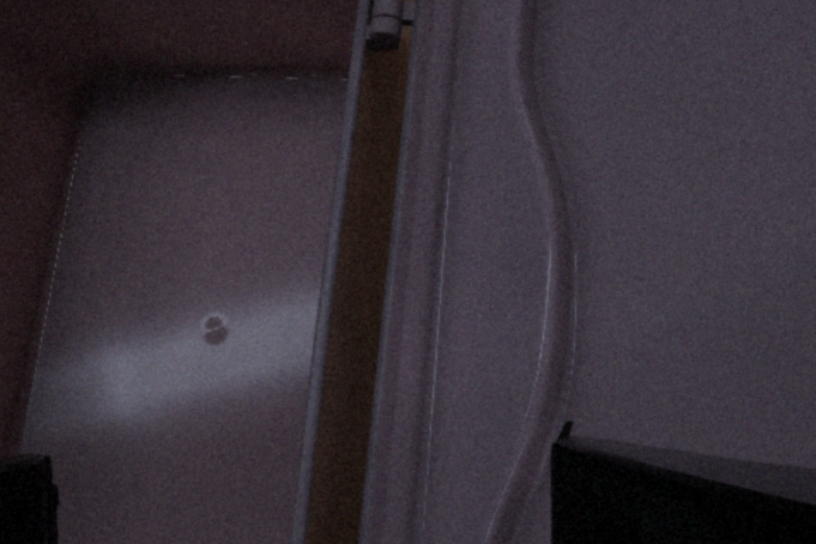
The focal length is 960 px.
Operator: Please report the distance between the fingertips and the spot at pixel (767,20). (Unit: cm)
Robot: 14.3 centimeters.
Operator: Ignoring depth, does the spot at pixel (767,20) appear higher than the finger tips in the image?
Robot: Yes.
